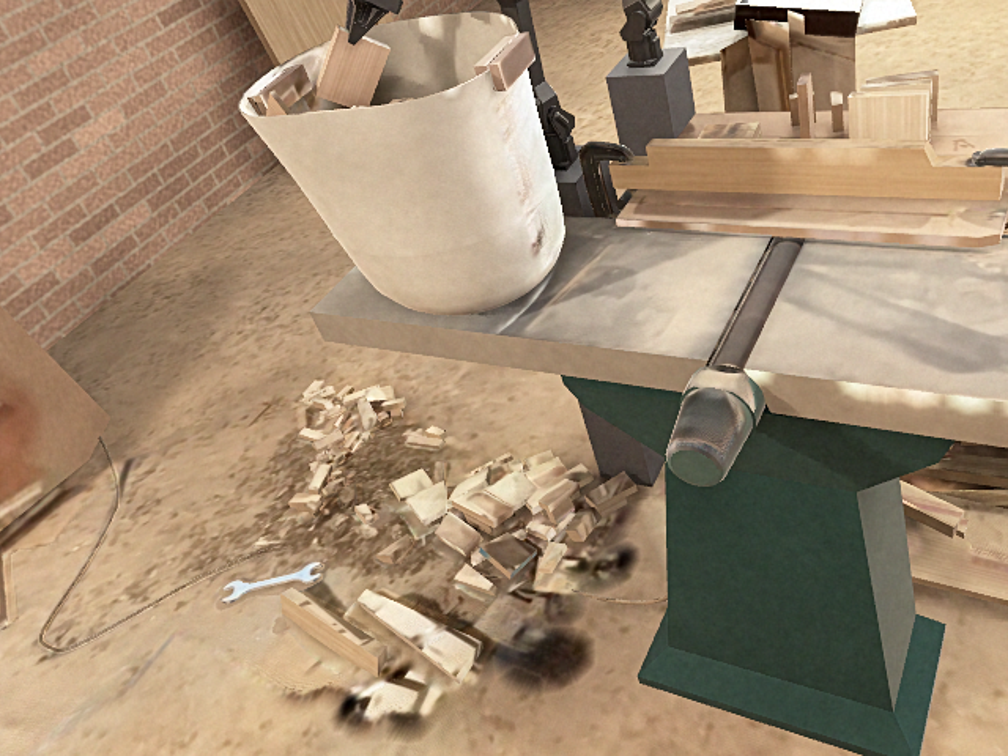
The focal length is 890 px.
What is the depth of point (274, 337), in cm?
313.5
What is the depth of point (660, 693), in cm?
174.4
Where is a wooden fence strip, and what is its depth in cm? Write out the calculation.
Pixel: (780, 175)
Opposite edges: (631, 159), (1004, 171)
Size in the image = √((1004 - 631)² + (171 - 159)²) = 373 px
Real size ≈ 58.0 cm
Depth = focal length · real size / size in the image = 890 · 58.0 / 373 = 138.4 cm
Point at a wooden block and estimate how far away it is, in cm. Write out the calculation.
Pixel: (344, 82)
Opposite edges: (324, 59), (379, 80)
Size in the image = √((379 - 324)² + (80 - 59)²) = 59 px
Real size ≈ 8.8 cm
Depth = focal length · real size / size in the image = 890 · 8.8 / 59 = 132.7 cm
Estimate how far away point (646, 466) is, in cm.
210.9
